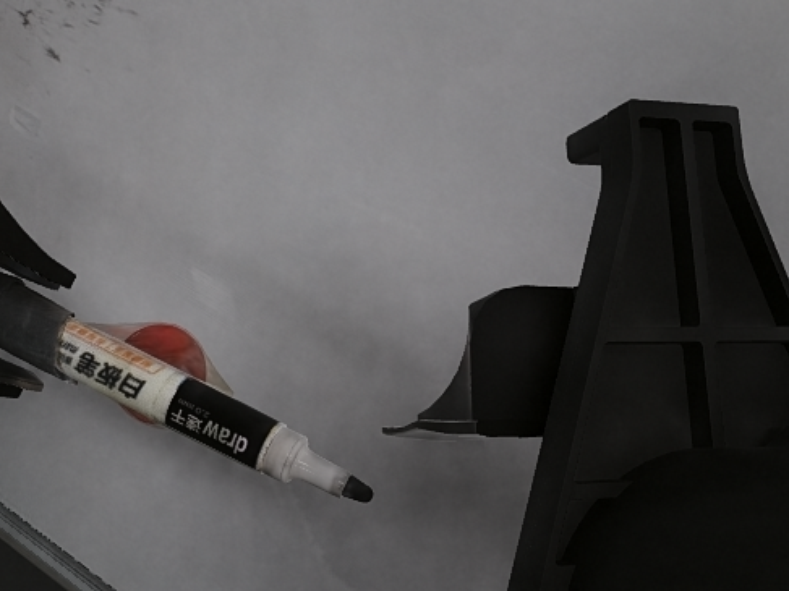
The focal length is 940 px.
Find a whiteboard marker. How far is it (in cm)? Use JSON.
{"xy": [75, 350], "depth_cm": 25.9}
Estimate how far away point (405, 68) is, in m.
0.306
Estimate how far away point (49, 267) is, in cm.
26.5
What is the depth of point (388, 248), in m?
0.324
